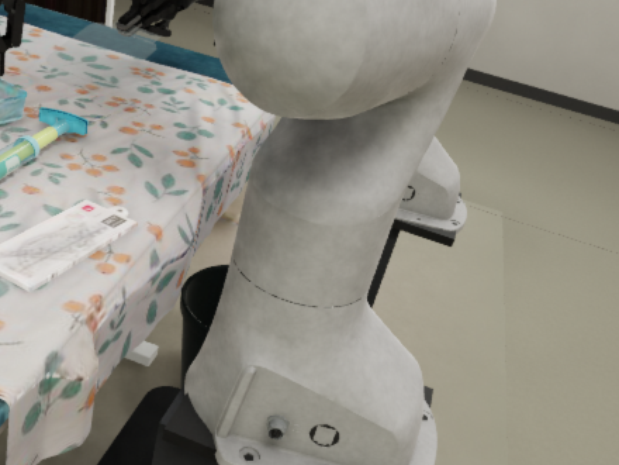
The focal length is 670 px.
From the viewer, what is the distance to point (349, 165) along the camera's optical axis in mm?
457

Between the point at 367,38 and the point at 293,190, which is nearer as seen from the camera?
the point at 367,38

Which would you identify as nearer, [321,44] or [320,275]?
[321,44]

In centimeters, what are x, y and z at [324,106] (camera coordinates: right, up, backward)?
(0.7, 6.5, -35.0)

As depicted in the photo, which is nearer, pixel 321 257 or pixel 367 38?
pixel 367 38

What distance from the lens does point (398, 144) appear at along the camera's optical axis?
46.5 centimetres

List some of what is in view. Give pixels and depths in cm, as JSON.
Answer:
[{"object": "white package", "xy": [23, 262], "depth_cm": 66.3}]

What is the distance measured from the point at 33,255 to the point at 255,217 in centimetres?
32.5

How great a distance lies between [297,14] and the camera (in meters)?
0.322

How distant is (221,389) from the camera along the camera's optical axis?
51.9 centimetres

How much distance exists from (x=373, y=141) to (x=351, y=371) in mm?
170

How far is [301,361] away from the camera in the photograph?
1.629ft

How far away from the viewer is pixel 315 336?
1.611 ft

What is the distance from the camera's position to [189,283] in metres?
1.425

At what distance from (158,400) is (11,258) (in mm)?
703

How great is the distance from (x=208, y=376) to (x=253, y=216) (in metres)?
0.150

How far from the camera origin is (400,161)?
1.528 feet

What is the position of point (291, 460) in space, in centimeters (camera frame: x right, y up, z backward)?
(-1.4, -17.8, -52.5)
